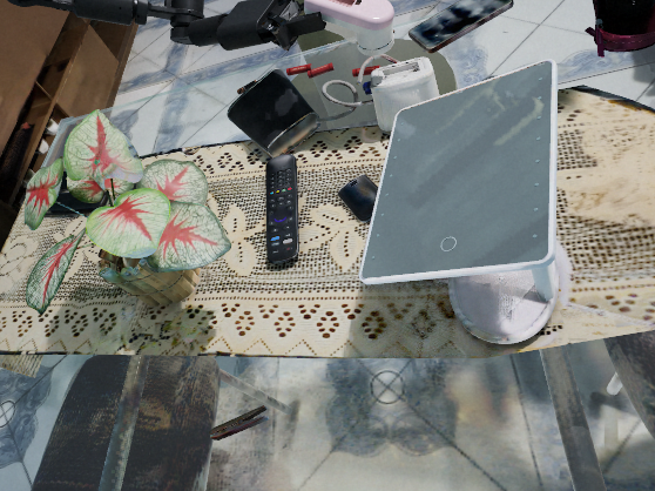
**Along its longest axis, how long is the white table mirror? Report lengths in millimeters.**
About 255 millimeters.

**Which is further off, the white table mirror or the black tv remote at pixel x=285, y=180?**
The black tv remote is the farther one.

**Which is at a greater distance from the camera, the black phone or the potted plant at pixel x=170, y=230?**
The black phone, by depth.

